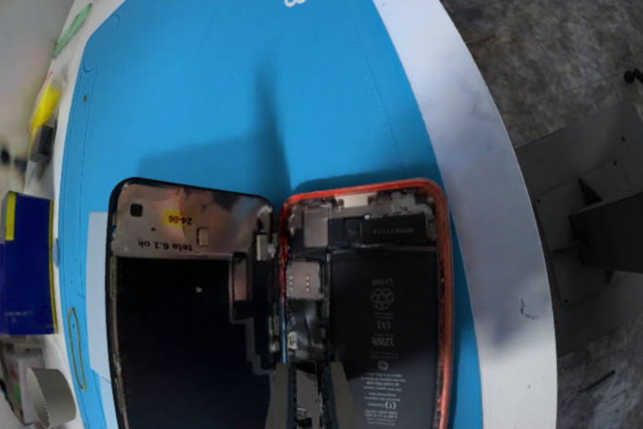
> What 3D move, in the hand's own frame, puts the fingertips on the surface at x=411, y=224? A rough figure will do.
right 4 cm, up 6 cm, forward 3 cm
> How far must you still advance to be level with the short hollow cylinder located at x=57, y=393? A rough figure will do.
7 cm
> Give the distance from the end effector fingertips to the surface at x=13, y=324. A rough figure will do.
33 cm
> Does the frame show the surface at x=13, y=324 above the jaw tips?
yes
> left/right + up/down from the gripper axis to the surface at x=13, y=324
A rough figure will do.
left 30 cm, down 10 cm
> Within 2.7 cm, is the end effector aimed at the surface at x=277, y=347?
yes
